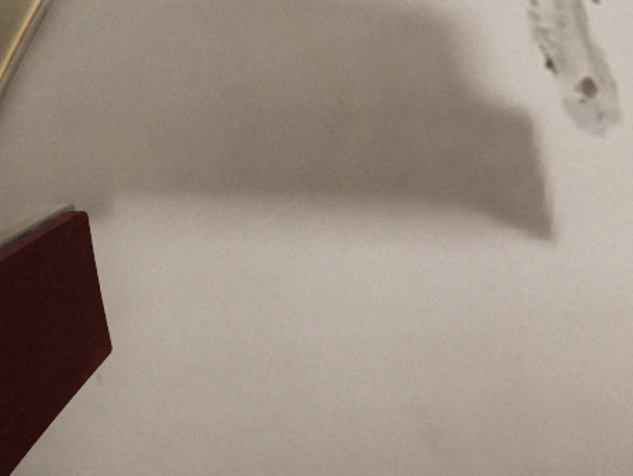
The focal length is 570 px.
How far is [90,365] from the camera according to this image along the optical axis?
0.08 metres

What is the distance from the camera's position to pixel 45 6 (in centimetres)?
14.3

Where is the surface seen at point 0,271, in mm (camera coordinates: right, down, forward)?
(-37, 3, 59)

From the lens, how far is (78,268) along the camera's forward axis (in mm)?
77

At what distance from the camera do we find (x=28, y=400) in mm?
63

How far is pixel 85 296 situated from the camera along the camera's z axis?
0.08 meters

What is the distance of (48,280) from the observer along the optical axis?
69mm

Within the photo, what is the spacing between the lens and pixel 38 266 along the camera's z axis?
0.220ft

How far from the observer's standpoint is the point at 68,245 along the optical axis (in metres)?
0.07

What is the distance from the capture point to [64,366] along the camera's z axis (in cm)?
7.2
